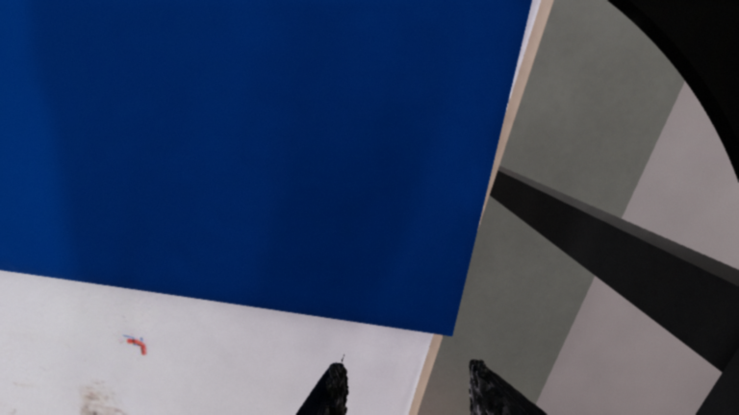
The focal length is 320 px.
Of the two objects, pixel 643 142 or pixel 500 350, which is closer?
pixel 643 142

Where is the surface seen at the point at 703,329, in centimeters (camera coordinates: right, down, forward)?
(18.1, 6.6, 17.5)

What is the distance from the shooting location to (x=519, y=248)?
854mm

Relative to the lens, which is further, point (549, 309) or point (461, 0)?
point (549, 309)

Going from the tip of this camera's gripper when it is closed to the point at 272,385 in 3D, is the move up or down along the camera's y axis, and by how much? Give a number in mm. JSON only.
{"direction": "down", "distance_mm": 41}

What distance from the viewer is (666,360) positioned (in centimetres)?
92.5

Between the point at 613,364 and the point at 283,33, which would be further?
the point at 613,364

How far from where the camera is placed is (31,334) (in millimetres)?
168

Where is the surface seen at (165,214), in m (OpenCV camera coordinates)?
(-0.088, 0.003, 0.140)

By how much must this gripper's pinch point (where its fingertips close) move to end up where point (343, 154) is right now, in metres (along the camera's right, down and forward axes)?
(-0.022, -0.073, 0.031)

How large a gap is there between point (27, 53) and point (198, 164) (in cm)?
7.5

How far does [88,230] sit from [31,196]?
0.027m

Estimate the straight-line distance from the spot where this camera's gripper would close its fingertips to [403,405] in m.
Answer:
0.088

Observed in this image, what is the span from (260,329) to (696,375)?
4.356 feet

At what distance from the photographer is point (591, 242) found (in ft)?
0.898

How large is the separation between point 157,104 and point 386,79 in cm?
9.0

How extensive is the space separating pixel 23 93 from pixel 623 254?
1.153 feet

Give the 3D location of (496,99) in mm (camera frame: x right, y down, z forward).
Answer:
(48, -41, 122)

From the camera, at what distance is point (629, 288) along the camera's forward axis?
0.743 ft

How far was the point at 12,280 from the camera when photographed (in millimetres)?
160

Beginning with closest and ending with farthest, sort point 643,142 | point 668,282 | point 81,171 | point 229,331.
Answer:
point 81,171, point 229,331, point 668,282, point 643,142

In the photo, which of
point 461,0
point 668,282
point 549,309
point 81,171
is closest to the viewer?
point 461,0

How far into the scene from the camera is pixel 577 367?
37.22 inches

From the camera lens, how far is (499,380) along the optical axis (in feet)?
0.274

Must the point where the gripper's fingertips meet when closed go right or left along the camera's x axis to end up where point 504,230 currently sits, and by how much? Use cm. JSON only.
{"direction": "right", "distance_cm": 34.0}

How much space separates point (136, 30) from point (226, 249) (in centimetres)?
9.1

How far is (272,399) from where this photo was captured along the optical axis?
0.172 metres
